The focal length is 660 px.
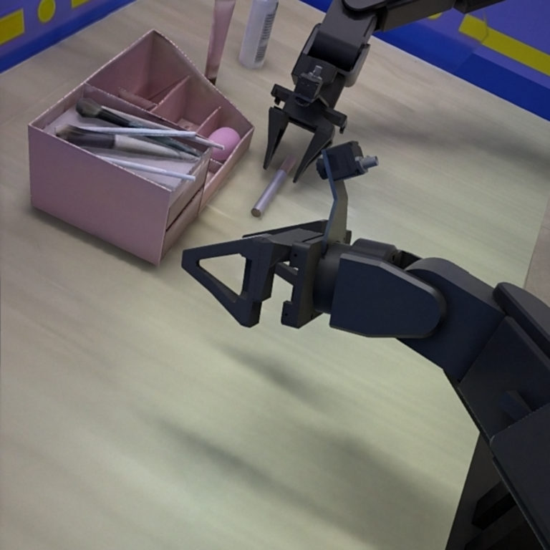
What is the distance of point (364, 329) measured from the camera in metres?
0.473

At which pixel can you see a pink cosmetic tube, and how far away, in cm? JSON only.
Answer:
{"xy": [217, 50], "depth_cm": 93.1}

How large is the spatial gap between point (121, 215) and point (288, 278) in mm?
217

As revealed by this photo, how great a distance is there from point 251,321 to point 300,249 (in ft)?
0.206

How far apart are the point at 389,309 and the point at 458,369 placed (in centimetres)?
6.3

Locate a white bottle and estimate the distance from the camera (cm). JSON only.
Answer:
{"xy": [251, 50], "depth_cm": 102.3}

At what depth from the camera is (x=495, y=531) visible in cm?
106.0

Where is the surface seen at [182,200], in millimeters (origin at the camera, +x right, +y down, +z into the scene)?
(-99, -80, 706)

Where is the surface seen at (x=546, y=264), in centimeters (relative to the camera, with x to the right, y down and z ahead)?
(88.1, -3.4, 213.1)

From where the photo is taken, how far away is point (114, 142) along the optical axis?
0.687 meters

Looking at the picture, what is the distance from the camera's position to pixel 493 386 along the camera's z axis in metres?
0.415

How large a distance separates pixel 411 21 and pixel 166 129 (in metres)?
0.385

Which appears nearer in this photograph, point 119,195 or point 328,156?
point 328,156

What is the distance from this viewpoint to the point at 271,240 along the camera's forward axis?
45.6 centimetres

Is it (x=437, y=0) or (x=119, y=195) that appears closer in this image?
(x=119, y=195)

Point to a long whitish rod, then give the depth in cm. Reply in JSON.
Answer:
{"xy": [133, 130], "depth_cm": 70.2}

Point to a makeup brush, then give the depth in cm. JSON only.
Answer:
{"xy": [96, 112], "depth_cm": 71.1}

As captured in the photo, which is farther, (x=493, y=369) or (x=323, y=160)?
(x=323, y=160)

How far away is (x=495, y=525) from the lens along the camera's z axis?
42.12 inches

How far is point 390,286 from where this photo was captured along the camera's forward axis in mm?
460

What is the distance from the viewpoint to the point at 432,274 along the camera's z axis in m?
0.456
